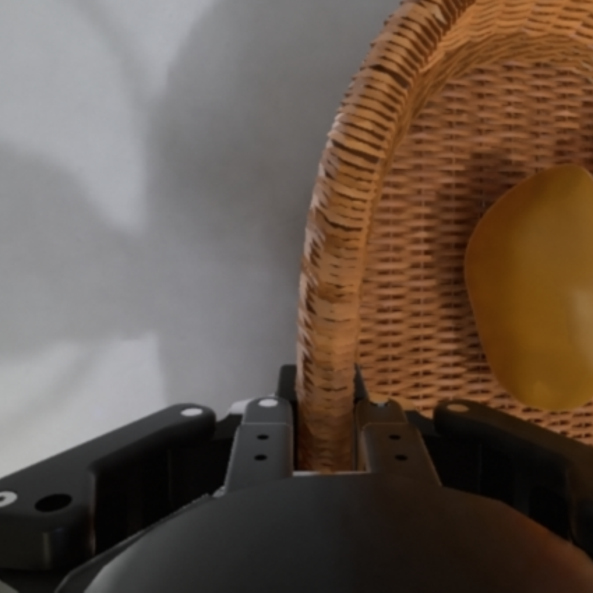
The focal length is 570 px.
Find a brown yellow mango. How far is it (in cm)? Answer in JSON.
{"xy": [539, 331], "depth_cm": 20.5}
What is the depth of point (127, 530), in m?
0.12
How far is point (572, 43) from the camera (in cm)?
24.9
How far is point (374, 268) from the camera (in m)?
0.23
